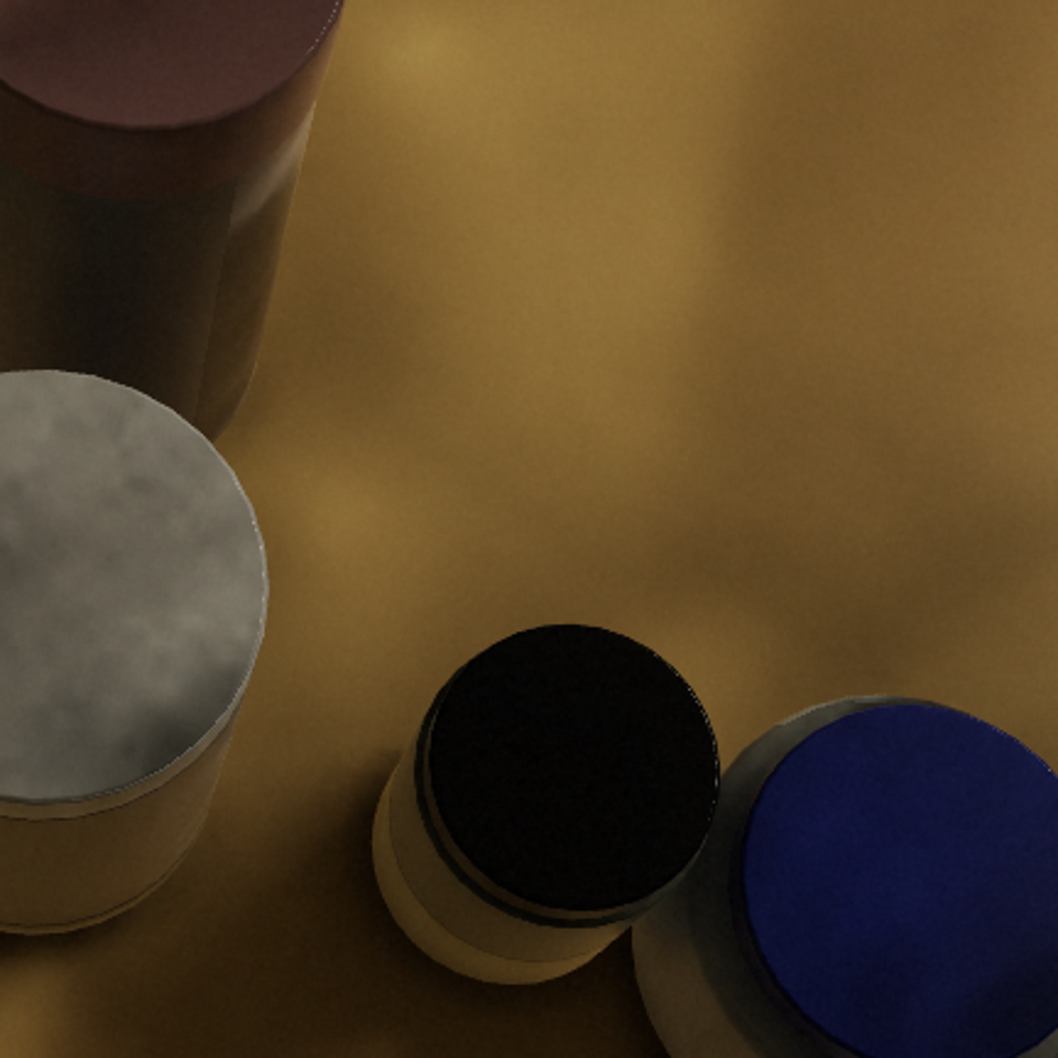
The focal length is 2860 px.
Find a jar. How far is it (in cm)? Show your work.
Position in the image: (557, 772)
Edge pixels: (414, 732), (680, 881)
Span in pixels = √((680 − 414)² + (881 − 732)²) = 305 px
Physical span ≈ 6.1 cm
Distance from the camera = focal length × physical span / span in pixels = 2860 × 6.1 / 305 = 57.2 cm
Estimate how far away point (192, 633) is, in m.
0.524
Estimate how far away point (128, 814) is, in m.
0.538
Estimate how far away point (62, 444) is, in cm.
53.3
